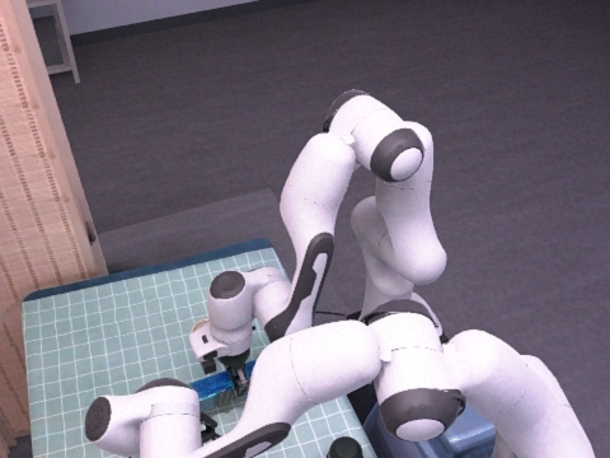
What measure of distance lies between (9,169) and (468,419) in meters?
1.21

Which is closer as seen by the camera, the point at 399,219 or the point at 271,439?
the point at 271,439

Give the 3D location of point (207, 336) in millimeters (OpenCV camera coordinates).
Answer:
(-201, 222, 1387)

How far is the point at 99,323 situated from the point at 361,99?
0.94 metres

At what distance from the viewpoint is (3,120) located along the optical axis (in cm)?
147.8

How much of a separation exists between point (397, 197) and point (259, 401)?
55.4 cm

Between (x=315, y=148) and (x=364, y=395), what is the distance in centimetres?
83.4

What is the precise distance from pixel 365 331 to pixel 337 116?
463mm

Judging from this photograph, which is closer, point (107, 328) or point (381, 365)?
point (381, 365)

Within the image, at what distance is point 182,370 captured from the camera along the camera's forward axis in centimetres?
163.8

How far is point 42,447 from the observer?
4.855 feet

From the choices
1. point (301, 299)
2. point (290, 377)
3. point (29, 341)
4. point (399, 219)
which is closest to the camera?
point (290, 377)

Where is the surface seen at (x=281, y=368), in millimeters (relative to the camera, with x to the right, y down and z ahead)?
(-34, 199, 962)

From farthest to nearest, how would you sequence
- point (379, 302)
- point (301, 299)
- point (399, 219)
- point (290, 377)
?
1. point (379, 302)
2. point (399, 219)
3. point (301, 299)
4. point (290, 377)

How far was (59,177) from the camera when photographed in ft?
5.33

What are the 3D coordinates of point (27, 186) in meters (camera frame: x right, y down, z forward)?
(-0.674, -0.103, 1.613)

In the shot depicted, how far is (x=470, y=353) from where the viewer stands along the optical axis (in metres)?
0.98

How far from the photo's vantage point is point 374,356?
94.8 centimetres

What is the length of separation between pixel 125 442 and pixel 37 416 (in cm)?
58.3

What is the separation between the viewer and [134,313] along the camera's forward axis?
1.77 m

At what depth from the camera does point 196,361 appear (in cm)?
166.0

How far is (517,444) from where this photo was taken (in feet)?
3.58

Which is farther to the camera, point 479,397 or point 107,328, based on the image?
point 107,328
